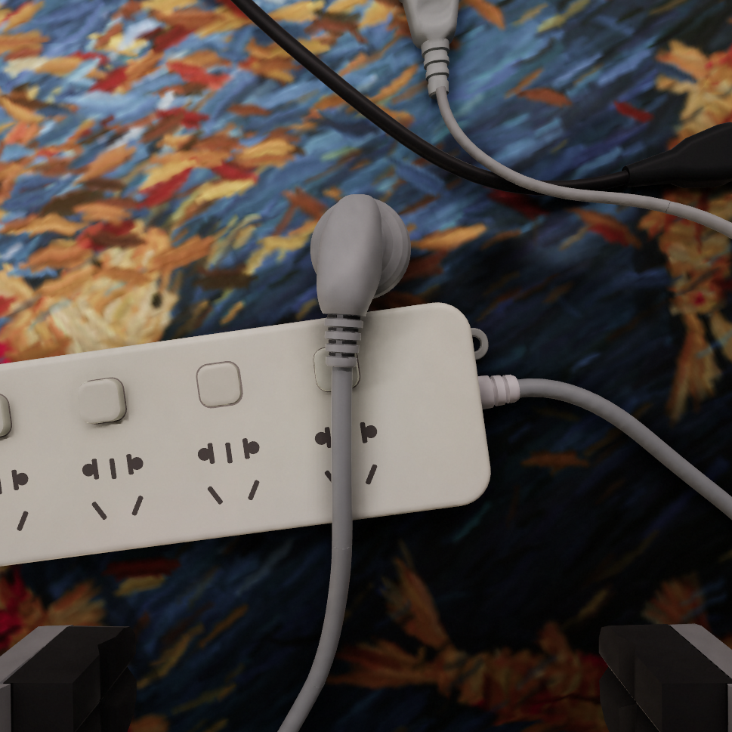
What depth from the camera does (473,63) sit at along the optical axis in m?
0.198

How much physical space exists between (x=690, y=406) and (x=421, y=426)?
0.115 m

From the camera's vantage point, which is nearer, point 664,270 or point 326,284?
point 326,284

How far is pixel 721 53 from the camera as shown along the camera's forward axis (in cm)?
19.7

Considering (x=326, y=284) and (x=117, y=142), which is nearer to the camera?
(x=326, y=284)

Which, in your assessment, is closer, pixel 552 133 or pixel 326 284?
pixel 326 284

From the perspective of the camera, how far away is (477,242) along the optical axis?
192 millimetres

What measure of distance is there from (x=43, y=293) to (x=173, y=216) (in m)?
0.063

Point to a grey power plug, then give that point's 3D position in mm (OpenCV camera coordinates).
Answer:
(347,248), at (-6, -37, 152)

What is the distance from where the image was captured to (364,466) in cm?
17.2

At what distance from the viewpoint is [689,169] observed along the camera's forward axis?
18.6cm

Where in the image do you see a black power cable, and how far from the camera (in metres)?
(274, 33), 0.182 metres

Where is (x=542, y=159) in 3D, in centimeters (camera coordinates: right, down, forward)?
(7.1, -8.4, 19.8)

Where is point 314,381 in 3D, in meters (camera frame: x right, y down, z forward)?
(-0.018, 0.005, 0.172)

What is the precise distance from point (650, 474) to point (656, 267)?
84mm

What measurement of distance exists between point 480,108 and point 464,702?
9.52 inches

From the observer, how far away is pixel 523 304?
0.199m

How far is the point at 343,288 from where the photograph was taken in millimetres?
151

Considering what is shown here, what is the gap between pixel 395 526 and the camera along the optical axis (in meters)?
0.200
